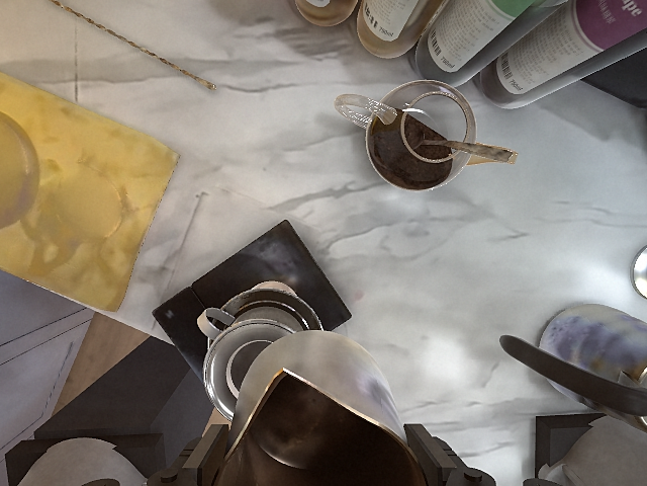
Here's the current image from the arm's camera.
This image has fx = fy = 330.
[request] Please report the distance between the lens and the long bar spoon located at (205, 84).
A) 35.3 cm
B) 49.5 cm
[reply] A
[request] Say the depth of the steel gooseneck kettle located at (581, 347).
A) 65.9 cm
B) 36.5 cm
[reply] B
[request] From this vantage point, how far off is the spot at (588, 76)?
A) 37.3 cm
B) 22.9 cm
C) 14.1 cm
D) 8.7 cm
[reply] A
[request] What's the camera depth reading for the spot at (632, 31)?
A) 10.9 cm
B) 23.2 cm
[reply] B
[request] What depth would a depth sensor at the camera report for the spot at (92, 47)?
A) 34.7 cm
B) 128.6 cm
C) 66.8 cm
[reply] A
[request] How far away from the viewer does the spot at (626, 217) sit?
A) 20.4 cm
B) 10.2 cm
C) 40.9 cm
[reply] C
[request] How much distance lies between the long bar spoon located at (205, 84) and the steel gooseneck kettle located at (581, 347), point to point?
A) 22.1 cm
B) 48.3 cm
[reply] B
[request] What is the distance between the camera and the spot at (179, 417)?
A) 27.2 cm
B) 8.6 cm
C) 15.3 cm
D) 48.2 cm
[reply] D
